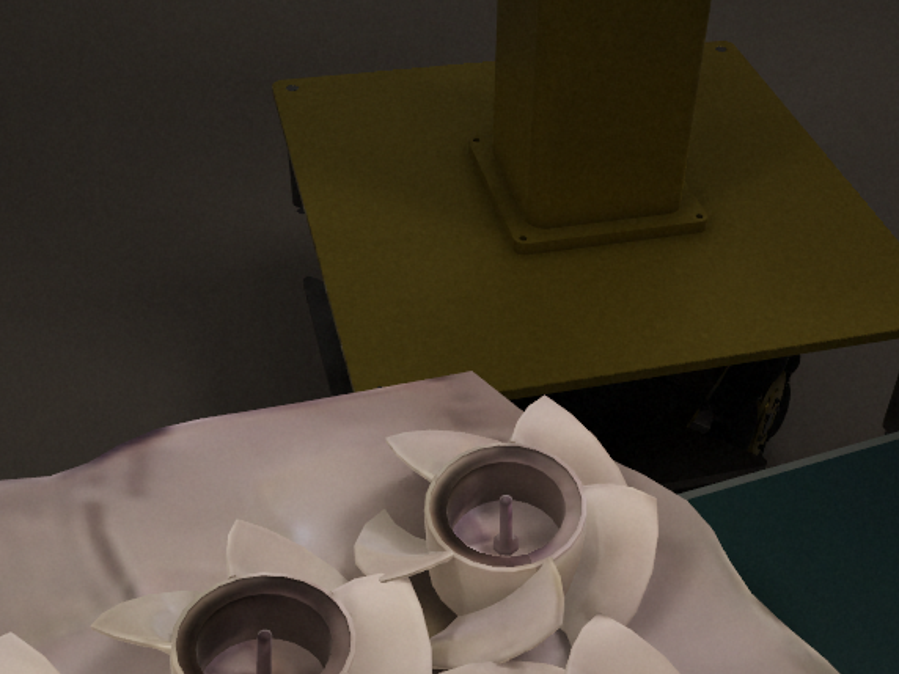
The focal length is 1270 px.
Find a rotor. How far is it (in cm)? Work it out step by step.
Location: (580, 547)
Edges: (362, 571), (654, 496)
Size in pixels = sqrt((654 - 362)^2 + (571 - 496)^2) = 301 px
Physical size: about 4.4 cm
Depth = focal length * physical size / size in pixels = 1270 * 4.4 / 301 = 18.6 cm
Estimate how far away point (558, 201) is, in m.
1.072
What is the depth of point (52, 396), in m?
1.327
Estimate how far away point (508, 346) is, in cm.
98.8
